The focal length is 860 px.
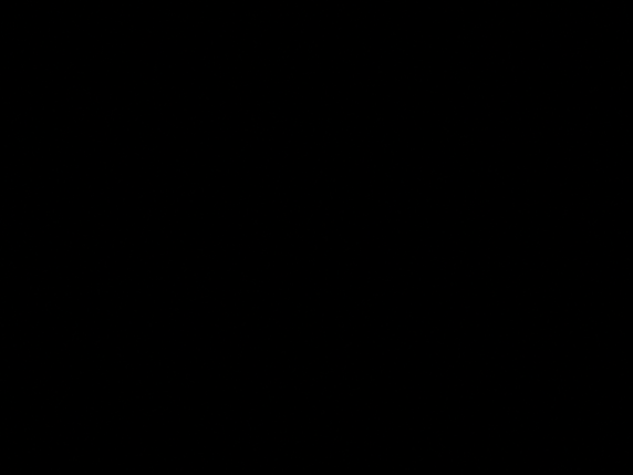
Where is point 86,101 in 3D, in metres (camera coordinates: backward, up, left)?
(-1.516, 0.243, 0.409)

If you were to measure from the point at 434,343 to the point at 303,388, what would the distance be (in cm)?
40.1

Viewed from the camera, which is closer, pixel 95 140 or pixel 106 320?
pixel 95 140

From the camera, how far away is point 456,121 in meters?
2.034

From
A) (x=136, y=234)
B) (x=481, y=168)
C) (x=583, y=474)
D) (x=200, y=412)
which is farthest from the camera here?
(x=583, y=474)

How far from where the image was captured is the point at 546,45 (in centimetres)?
212.3

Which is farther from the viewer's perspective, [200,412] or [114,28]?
[200,412]

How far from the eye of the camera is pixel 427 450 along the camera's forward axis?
7.722 feet

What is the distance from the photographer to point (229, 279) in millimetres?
1811

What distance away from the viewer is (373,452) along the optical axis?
7.329 feet

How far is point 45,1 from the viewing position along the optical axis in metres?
1.423

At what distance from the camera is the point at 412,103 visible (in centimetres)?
194.2

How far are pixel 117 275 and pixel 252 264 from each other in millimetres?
305

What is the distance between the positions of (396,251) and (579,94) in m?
0.657

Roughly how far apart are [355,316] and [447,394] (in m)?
0.447

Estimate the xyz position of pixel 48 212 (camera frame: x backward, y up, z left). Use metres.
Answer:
(-1.539, 0.046, 0.487)

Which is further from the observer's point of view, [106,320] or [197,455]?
[197,455]

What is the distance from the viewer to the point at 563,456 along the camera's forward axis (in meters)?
2.737

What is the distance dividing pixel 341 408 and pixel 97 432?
0.631m

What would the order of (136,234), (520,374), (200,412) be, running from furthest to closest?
(520,374) → (200,412) → (136,234)

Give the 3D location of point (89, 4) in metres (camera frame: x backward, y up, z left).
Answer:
(-1.466, 0.401, 0.392)

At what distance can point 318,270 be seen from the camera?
1940 millimetres

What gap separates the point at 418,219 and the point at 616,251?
80.2cm
